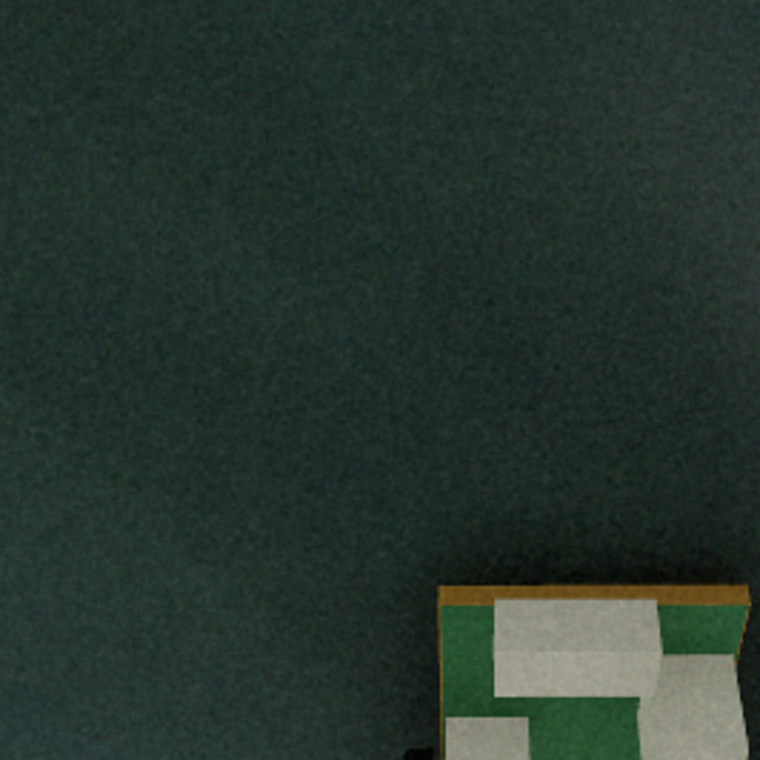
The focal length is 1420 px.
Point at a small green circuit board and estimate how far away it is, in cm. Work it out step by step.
Pixel: (638, 721)
Edges: (440, 750), (747, 750)
Size in the image = 747 - 440 = 307 px
Actual size ≈ 1.7 cm
Distance from the camera = focal length · actual size / size in the image = 1420 · 1.7 / 307 = 7.9 cm
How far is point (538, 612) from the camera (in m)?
0.070
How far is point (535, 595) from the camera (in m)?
0.071
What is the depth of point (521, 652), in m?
0.068
